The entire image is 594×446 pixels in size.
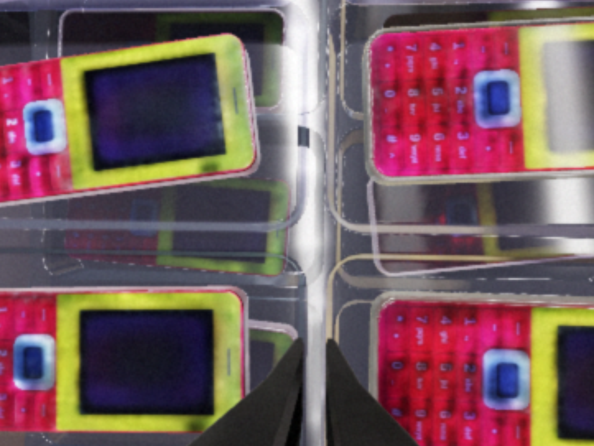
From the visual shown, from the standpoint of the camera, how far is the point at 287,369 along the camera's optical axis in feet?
0.261

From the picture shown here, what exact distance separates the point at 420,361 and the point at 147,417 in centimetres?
10.0

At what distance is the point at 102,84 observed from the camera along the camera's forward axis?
114 mm

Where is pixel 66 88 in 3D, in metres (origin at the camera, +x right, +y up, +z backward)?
(-0.086, 0.050, -0.115)

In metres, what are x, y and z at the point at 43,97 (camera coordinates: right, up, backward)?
(-0.095, 0.047, -0.115)

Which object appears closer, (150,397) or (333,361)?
(333,361)

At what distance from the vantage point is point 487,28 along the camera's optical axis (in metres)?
0.101

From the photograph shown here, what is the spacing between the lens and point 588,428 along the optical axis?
94 millimetres

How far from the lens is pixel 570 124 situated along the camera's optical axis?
98 millimetres

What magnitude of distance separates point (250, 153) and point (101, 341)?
0.289ft

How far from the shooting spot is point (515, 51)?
0.100 metres

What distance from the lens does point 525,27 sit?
0.100 metres

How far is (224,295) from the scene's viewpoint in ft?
0.352

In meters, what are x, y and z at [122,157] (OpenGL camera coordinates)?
(-0.064, 0.024, -0.112)

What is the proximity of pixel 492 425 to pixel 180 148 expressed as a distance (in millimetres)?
146

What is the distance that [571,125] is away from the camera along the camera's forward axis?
0.320 feet

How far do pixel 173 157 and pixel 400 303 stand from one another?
3.83 inches

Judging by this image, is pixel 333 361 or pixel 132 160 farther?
pixel 132 160

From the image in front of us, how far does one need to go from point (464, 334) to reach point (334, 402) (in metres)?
0.060
